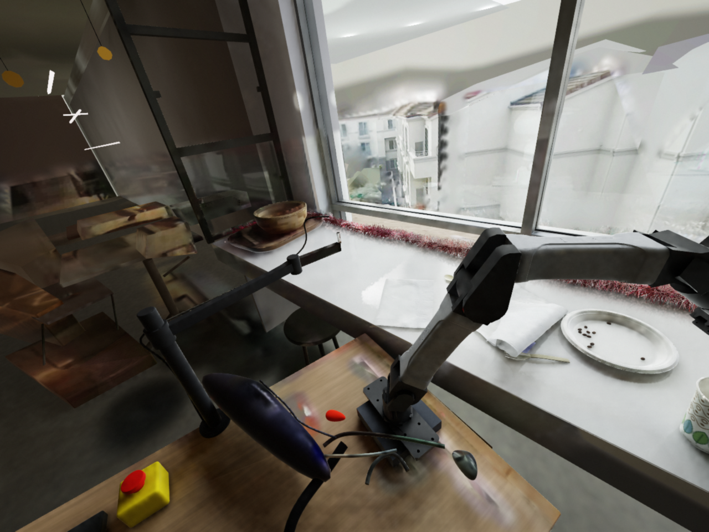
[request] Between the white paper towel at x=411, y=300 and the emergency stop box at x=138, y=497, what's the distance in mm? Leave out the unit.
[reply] 827
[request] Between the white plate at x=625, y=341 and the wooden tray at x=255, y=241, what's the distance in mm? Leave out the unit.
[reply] 1622
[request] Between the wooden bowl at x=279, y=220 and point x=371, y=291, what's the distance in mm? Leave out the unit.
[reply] 834
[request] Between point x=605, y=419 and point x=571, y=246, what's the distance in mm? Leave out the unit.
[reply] 434
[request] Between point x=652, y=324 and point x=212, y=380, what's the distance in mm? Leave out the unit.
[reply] 1191
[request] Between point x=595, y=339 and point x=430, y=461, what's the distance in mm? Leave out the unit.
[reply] 543
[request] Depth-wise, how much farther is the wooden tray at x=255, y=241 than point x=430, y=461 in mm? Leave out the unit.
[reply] 1054
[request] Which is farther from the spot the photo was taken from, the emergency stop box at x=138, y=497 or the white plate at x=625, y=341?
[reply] white plate
